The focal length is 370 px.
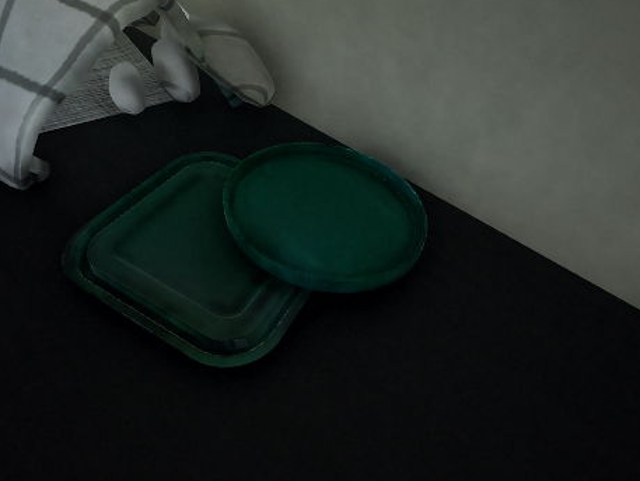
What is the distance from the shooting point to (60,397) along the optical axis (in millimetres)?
104

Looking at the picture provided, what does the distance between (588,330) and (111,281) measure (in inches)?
6.99

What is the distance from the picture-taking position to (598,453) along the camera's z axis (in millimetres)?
118

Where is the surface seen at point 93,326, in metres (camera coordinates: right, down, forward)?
(-0.078, 0.029, 0.121)

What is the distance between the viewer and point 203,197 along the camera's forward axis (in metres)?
0.16

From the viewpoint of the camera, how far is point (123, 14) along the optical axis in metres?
0.15

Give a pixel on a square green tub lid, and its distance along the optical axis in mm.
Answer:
[171, 239], 144 mm

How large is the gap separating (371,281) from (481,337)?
4.5 cm

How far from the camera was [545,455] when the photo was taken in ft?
0.38

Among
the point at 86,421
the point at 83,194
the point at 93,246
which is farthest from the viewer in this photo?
the point at 83,194

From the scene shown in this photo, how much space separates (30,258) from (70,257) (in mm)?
20

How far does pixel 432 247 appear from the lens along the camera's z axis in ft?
0.55

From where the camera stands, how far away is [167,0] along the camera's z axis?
17.5 cm

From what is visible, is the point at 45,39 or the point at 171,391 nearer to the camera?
the point at 171,391

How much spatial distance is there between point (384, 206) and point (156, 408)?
4.70 inches

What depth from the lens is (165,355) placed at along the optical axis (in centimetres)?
11.8

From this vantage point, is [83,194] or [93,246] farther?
[83,194]

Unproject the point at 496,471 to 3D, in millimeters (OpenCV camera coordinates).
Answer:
(50, 66, 110)

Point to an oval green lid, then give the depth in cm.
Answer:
(294, 234), 14.7 cm
